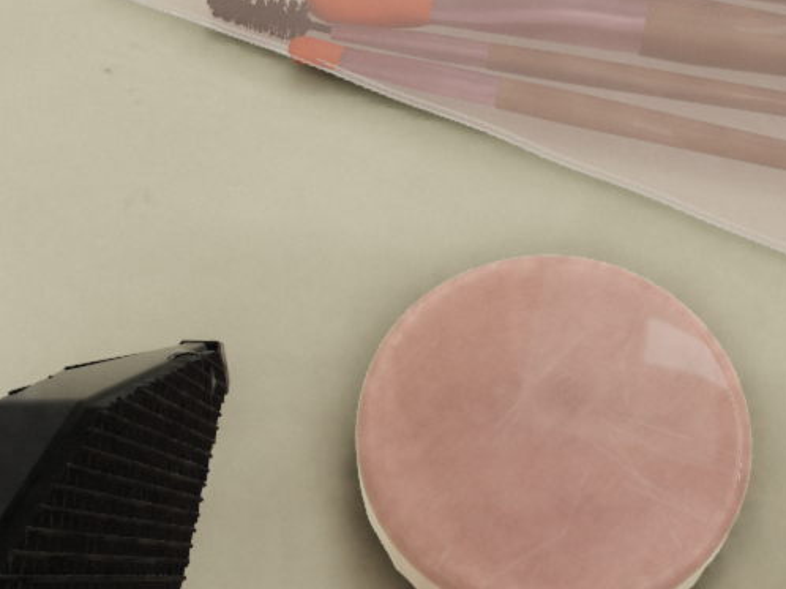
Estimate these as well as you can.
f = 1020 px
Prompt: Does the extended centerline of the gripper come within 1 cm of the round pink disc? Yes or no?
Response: No

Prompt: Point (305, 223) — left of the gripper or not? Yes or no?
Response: Yes

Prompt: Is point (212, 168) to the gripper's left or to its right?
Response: left

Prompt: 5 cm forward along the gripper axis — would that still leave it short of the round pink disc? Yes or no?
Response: No

